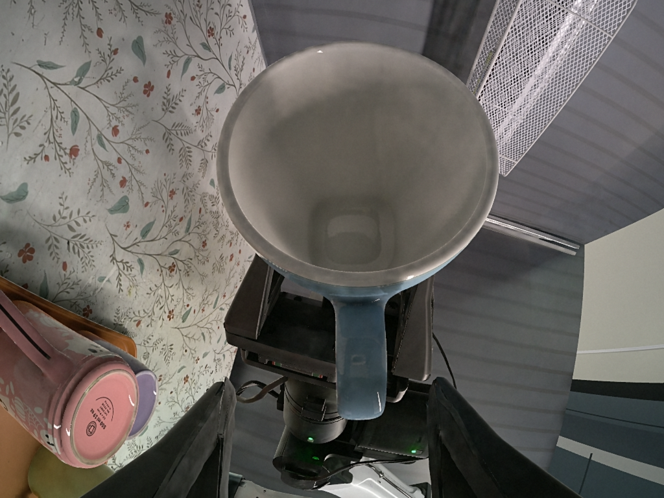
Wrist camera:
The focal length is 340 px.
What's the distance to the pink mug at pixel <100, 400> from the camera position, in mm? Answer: 166 millimeters.
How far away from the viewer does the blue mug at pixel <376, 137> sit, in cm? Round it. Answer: 15 centimeters.
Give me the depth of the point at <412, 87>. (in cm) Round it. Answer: 11 centimeters.
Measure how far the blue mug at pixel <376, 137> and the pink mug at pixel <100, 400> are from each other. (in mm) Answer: 225 millimeters.
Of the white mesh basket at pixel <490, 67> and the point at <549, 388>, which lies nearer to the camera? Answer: The white mesh basket at pixel <490, 67>.
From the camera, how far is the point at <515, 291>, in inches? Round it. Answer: 33 inches.
